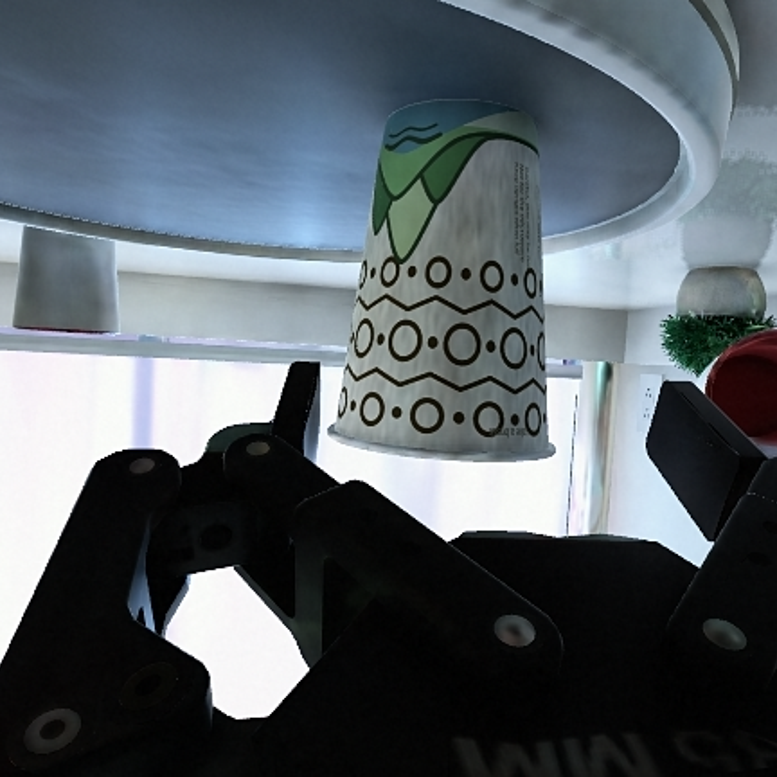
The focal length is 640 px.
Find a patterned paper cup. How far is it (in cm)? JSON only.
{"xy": [482, 348], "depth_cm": 21.4}
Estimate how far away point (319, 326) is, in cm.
114.4
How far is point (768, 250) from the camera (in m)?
0.582
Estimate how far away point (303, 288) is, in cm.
113.4
